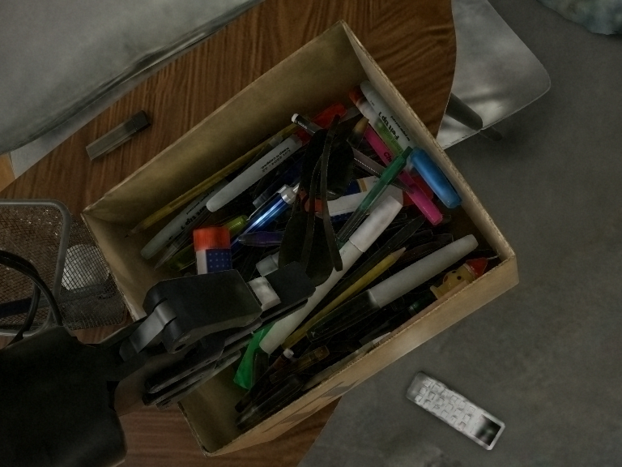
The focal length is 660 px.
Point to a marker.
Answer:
[226,194]

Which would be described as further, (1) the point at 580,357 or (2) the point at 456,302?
(1) the point at 580,357

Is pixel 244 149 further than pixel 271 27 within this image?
No

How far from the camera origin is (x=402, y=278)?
0.45 meters

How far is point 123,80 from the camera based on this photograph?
3.298 ft

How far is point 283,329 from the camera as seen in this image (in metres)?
0.47

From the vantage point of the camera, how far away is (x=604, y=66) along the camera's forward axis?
96.1cm

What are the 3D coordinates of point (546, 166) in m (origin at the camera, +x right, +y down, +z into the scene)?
(0.347, -0.099, 0.956)

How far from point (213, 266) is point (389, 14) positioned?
10.38 inches

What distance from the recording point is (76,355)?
0.979 feet

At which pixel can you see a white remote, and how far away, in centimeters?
[443, 408], 92.6 centimeters

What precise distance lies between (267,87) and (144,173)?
0.354 feet

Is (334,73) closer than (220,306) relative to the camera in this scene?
No

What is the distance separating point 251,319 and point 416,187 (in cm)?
18.5

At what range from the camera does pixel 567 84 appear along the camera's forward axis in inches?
38.34

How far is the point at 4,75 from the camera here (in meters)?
0.95

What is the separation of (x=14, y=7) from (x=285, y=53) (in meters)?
0.57

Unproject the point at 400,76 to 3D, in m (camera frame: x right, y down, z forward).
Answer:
(0.075, -0.130, 0.543)

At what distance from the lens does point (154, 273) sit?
51.7 cm
